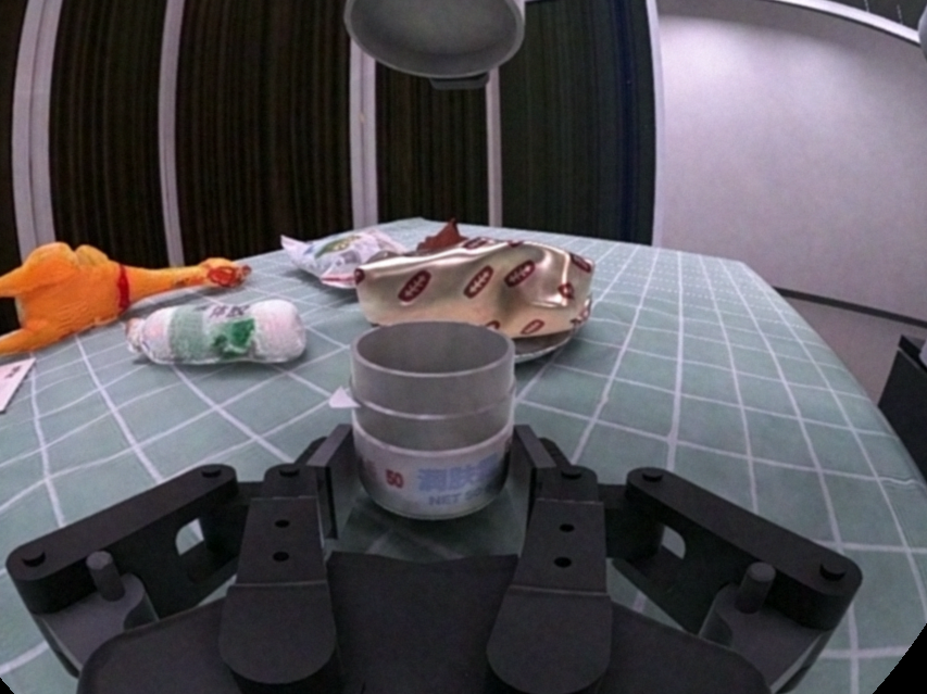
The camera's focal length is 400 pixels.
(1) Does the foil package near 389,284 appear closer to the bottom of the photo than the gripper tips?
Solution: no
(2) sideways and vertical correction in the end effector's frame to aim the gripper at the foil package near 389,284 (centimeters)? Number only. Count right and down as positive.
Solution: [-2.8, -5.8]
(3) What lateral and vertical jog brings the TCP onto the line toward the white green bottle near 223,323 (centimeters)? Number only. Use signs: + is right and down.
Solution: [-12.2, -3.7]
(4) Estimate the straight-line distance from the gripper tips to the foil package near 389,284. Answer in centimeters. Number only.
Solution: 12.8
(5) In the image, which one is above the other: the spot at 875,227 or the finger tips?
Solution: the spot at 875,227
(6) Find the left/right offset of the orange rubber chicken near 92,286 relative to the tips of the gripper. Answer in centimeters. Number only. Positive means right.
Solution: -29.7
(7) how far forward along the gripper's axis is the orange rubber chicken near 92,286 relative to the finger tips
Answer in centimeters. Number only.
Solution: 12.8
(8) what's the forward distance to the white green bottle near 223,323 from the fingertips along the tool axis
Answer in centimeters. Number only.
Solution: 8.3
